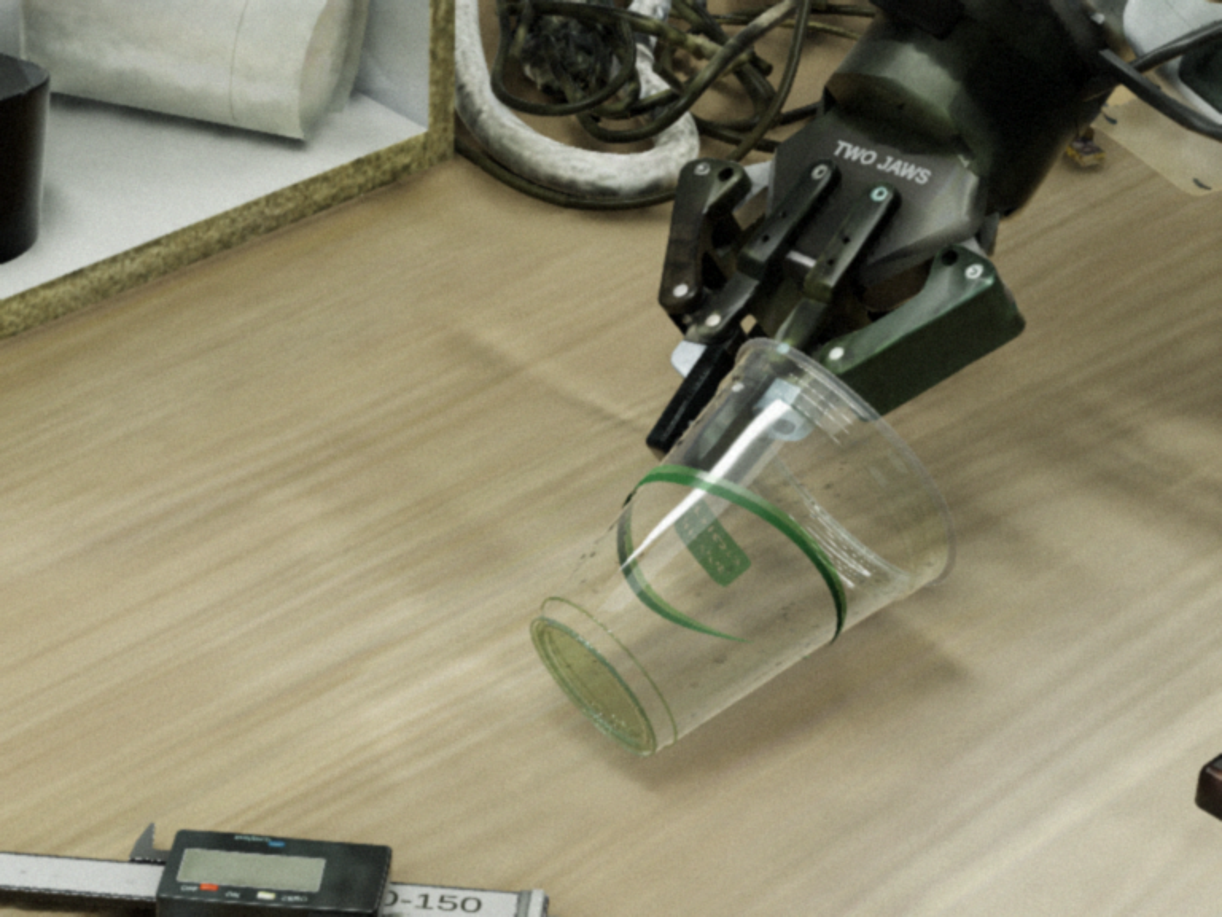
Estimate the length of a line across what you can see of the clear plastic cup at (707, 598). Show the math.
Real span ≈ 12.5 cm
Endpoints: (587, 719), (884, 421)
Span in the image = √((884 - 587)² + (719 - 421)²) = 421 px
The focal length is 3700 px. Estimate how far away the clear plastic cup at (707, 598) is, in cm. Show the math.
Depth = focal length × real span / span in the image = 3700 × 12.5 / 421 = 109.9 cm
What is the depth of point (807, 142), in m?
1.156
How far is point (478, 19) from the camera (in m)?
1.467
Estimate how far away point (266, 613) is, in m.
1.140
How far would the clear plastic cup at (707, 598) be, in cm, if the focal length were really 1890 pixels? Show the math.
Depth = focal length × real span / span in the image = 1890 × 12.5 / 421 = 56.1 cm
